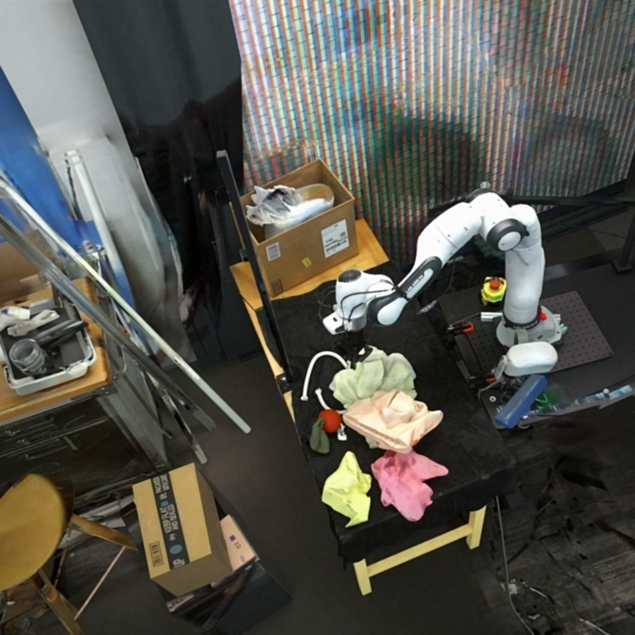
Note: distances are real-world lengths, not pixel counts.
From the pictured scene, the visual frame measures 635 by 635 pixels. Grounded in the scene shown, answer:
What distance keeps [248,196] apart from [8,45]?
0.928 meters

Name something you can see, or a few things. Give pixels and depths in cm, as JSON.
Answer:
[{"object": "long white tube", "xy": [121, 302], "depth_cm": 295.2}, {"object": "closed cardboard box", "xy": [195, 562], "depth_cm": 232.7}, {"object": "stool", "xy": [36, 528], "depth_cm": 248.3}, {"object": "rail", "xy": [162, 379], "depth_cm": 301.5}]

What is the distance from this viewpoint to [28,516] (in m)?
2.508

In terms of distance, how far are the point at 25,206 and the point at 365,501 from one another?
161.7cm

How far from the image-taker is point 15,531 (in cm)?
248.3

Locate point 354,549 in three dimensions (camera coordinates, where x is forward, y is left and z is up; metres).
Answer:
(2.317, -0.118, -0.743)

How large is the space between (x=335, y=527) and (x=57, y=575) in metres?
1.301

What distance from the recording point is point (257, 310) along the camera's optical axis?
109.21 inches

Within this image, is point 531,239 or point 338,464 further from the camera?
point 338,464

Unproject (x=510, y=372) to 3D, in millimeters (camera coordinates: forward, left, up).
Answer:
(2388, -635, -181)

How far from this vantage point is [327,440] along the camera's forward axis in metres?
2.375

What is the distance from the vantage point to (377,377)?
244.7 cm

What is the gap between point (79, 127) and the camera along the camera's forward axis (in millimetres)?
2557

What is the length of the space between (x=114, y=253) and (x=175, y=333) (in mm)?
639

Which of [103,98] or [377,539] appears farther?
[103,98]

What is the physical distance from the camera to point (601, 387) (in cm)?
250.2

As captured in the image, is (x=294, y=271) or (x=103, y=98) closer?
(x=103, y=98)

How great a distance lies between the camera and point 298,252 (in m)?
2.691
